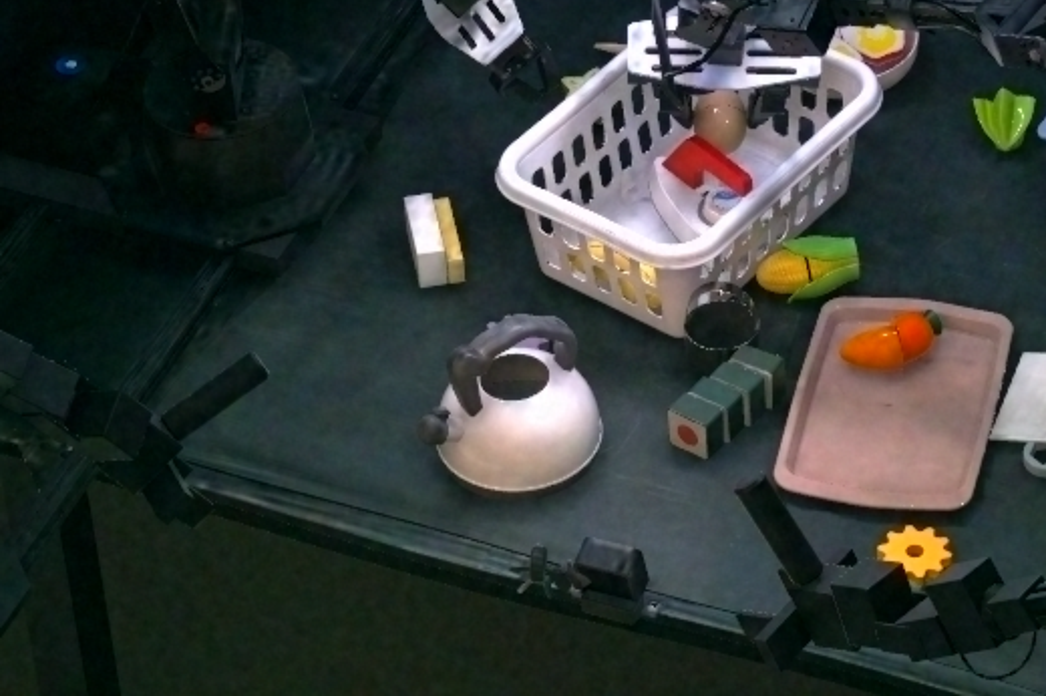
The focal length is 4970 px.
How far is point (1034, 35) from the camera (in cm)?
353.0
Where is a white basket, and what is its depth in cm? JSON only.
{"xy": [787, 171], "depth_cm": 378.6}
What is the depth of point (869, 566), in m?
3.29
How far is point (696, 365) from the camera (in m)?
3.78
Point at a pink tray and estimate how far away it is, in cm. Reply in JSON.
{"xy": [900, 447], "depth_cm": 371.1}
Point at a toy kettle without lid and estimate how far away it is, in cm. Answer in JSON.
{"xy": [501, 453], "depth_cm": 366.5}
